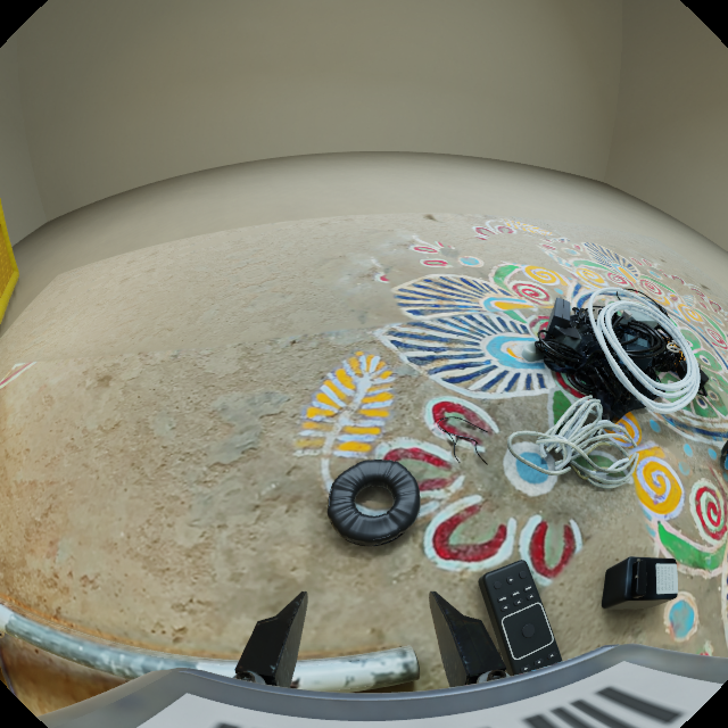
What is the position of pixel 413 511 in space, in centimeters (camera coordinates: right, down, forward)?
(4.2, 12.6, 26.2)

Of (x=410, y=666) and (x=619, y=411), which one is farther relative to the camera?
(x=619, y=411)

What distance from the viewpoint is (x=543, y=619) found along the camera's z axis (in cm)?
18.1

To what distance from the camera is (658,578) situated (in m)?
0.165

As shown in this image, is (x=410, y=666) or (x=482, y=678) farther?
(x=410, y=666)

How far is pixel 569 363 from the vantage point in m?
0.407

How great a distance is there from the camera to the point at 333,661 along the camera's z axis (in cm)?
16.6

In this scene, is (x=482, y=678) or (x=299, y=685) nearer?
(x=482, y=678)

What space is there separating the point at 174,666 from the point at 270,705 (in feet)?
0.880

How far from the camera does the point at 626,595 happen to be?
6.48 inches

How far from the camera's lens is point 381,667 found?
16.0 cm

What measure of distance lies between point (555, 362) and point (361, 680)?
42.8 centimetres

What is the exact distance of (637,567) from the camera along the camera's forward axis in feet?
0.573

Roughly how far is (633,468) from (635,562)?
143 millimetres

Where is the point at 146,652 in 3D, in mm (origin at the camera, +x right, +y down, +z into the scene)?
(-165, 219, 144)

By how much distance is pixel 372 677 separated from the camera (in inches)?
6.05

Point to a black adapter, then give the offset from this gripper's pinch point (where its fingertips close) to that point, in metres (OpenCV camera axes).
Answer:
(648,582), offset (0.245, 0.089, 0.046)

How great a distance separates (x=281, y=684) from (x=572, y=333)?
50.5cm

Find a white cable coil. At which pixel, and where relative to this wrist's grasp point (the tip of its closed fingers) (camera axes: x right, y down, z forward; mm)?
(671,407), offset (410, -42, 187)
